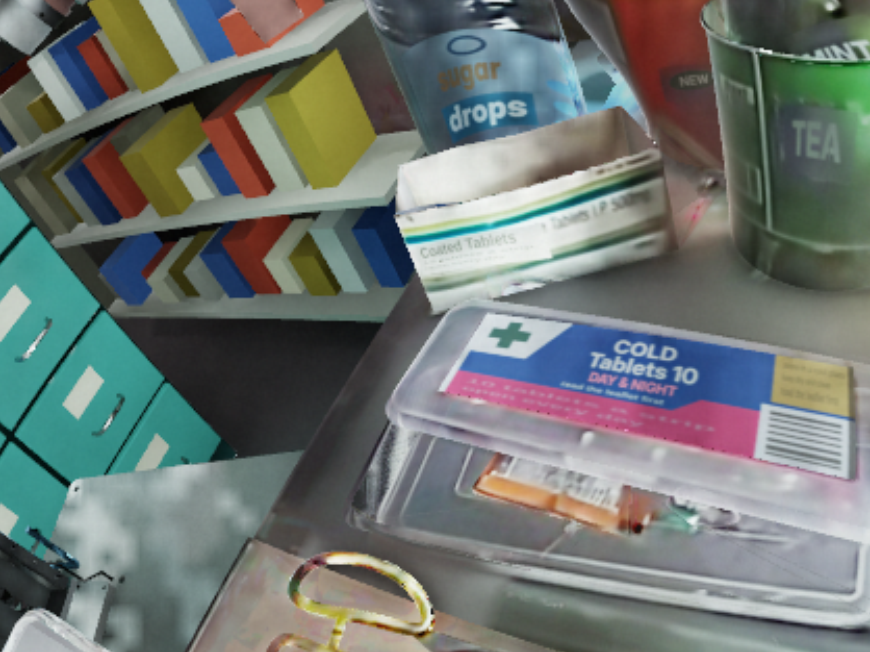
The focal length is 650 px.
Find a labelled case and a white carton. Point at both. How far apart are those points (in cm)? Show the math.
Labelled case: pixel (504, 361), depth ≈ 30.2 cm
White carton: pixel (602, 188), depth ≈ 32.0 cm
Difference in the image plane ≈ 10.6 cm
Depth difference = 32.0 − 30.2 = 1.8 cm
Straight-line distance = √(difference in the image plane² + depth difference²) = √(10.6² + 1.8²) = 10.8 cm
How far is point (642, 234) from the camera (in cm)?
34.4
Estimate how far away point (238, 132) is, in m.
1.07
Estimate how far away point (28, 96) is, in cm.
116.7
